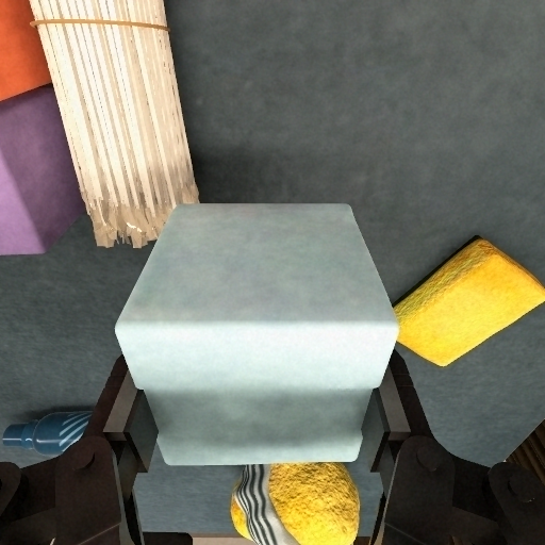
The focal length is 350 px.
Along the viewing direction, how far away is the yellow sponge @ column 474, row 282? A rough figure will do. It's roughly 10 in from the lens.
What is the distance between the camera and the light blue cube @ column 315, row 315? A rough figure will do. I'd say 3 in.
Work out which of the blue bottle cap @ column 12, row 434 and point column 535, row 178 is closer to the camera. Point column 535, row 178.
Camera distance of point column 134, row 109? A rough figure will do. Its depth is about 6 in.
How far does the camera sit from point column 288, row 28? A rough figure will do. That's 7 in.
